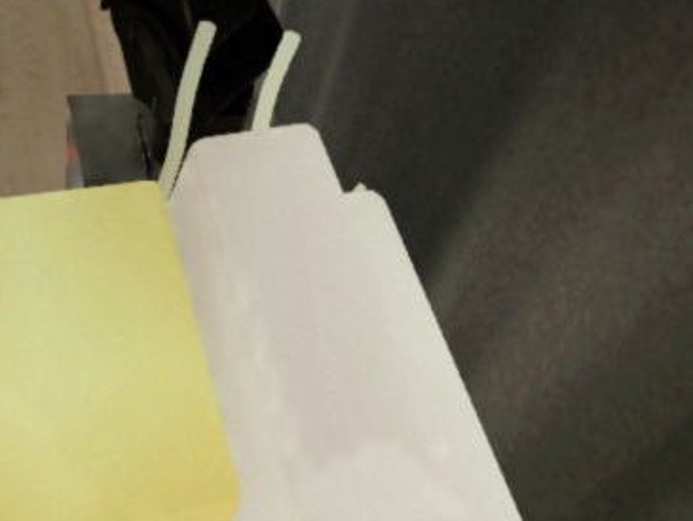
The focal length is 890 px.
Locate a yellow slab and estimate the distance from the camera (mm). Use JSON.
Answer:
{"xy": [80, 272], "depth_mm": 225}

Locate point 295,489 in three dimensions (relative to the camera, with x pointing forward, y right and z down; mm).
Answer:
(187, -11, 48)

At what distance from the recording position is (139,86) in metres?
0.486

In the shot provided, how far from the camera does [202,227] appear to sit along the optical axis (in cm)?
23.2

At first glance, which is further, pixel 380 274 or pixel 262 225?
pixel 380 274

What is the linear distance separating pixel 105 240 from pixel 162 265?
1.7 centimetres

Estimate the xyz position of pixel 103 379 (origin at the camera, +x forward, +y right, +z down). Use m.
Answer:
(0.208, -0.058, 0.028)

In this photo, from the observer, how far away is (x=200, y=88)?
1.542 feet

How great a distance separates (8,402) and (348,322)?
0.081 meters

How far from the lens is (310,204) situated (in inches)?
9.08

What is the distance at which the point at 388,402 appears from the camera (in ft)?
0.657

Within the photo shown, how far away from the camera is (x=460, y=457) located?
226 millimetres

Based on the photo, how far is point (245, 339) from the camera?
0.683 feet

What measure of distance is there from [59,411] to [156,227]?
0.196 ft

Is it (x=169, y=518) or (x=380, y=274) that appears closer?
(x=169, y=518)

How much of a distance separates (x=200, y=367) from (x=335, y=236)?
0.155ft

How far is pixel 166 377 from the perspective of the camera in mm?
211

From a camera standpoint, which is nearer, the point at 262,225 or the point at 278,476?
the point at 278,476
